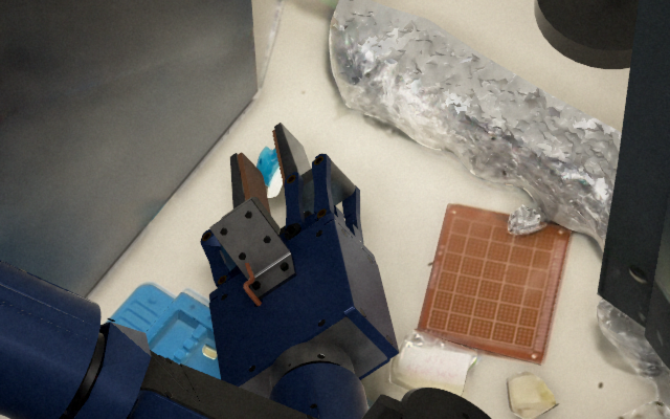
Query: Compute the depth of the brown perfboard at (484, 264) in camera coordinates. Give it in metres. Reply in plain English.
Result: The distance from the camera to the brown perfboard at (484, 264) is 1.51m.
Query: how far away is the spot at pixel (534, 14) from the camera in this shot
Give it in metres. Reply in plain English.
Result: The spot at pixel (534, 14) has a depth from the camera of 1.60m.
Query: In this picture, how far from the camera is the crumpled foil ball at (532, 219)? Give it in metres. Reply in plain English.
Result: The z-distance from the camera to the crumpled foil ball at (532, 219) is 1.51m.
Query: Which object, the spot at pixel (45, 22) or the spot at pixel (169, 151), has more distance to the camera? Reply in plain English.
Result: Between the spot at pixel (45, 22) and the spot at pixel (169, 151), the greater distance from the camera belongs to the spot at pixel (169, 151).
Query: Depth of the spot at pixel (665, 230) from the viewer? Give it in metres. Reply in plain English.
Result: The spot at pixel (665, 230) has a depth from the camera of 1.34m.
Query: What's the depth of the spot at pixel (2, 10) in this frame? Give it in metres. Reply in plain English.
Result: The estimated depth of the spot at pixel (2, 10) from the camera is 1.25m.
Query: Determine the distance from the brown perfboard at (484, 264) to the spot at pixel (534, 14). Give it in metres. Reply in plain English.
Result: distance from the brown perfboard at (484, 264) to the spot at pixel (534, 14) is roughly 0.18m
